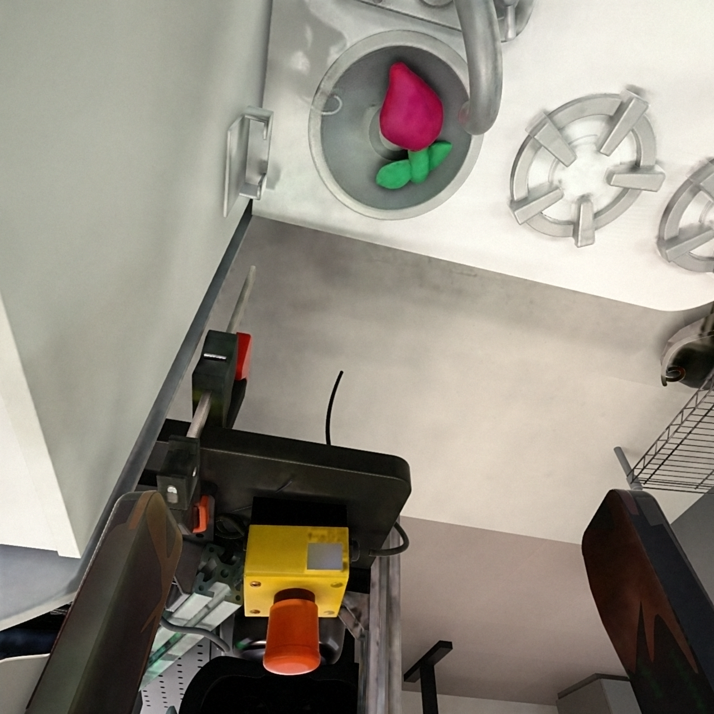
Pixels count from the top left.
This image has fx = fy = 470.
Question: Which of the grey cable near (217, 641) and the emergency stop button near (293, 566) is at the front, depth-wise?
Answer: the emergency stop button

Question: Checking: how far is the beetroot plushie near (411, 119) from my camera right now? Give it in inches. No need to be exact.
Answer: 16 in

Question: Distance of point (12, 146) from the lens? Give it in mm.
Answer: 104 mm

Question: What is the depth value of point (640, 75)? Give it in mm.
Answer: 402 mm

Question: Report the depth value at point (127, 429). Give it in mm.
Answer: 224 mm

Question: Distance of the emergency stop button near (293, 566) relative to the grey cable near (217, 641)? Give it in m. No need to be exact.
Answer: 0.14 m

